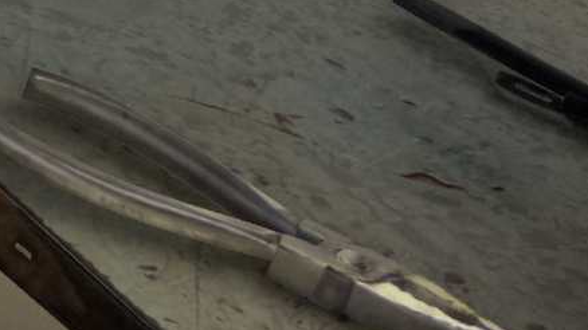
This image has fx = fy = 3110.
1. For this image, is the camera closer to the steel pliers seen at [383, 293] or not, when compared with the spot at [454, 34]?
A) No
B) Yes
B
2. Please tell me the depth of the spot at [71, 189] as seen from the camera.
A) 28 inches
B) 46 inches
A
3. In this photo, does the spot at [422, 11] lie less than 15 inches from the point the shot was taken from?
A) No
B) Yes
A
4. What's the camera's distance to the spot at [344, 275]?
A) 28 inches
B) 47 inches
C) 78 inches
A
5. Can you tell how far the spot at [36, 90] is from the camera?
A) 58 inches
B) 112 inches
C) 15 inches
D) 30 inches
D
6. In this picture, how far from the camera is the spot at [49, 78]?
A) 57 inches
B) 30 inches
B
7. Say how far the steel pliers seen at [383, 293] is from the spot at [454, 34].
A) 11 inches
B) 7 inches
B
